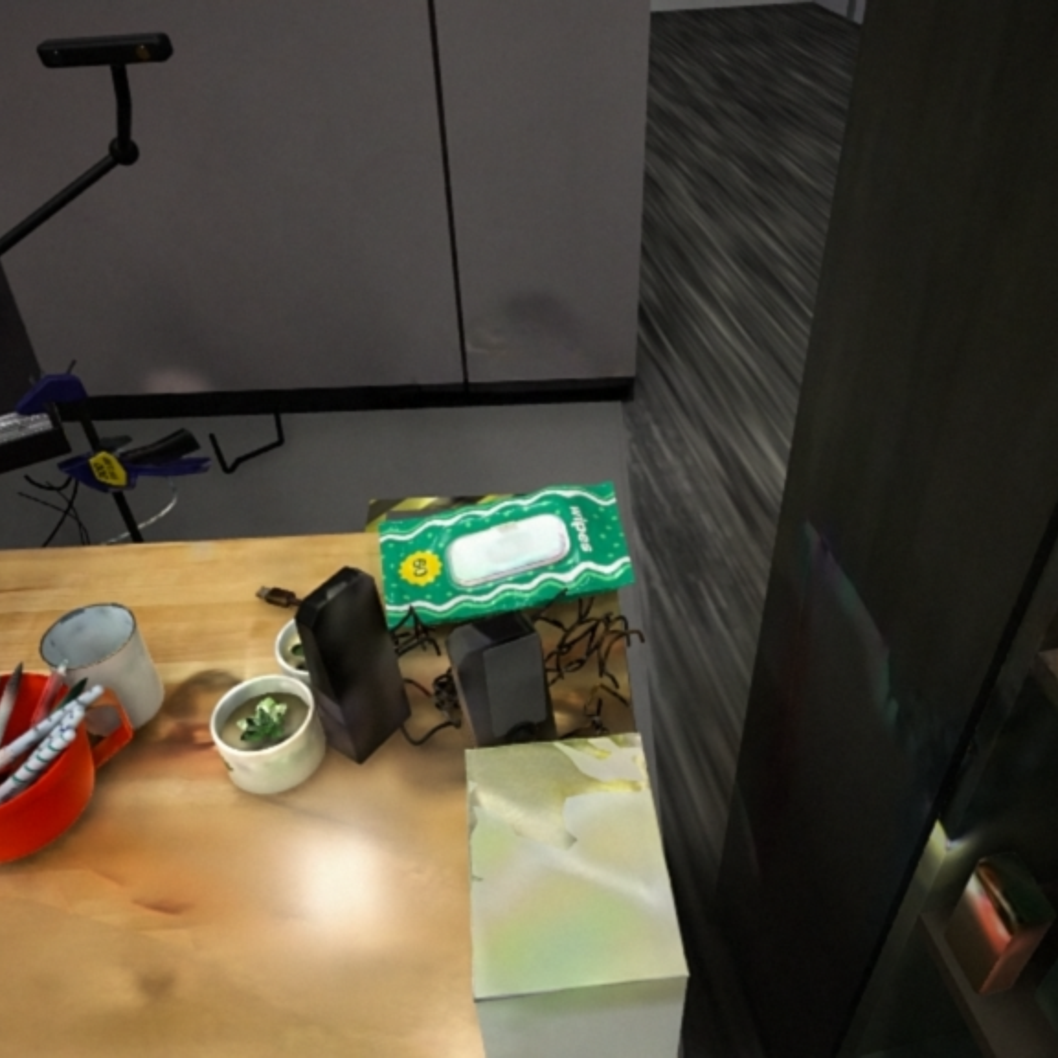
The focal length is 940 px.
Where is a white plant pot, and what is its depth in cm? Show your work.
Pixel: (276, 711)
Opposite edges: (250, 679), (287, 789)
Apparent size = sqrt((287 - 250)**2 + (789 - 679)**2) = 116 px
Physical size ~ 9.6 cm
Depth = focal length * physical size / apparent size = 940 * 9.6 / 116 = 77.8 cm
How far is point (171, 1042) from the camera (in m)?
0.618
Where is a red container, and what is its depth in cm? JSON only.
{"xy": [70, 779], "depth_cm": 71.2}
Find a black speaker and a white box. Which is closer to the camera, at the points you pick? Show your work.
Black speaker: pixel (364, 697), depth ~ 75.7 cm
White box: pixel (574, 842), depth ~ 55.2 cm
Compare the depths: 55.2 < 75.7
Closer: white box
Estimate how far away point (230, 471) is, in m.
2.711
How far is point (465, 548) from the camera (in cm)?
93.8
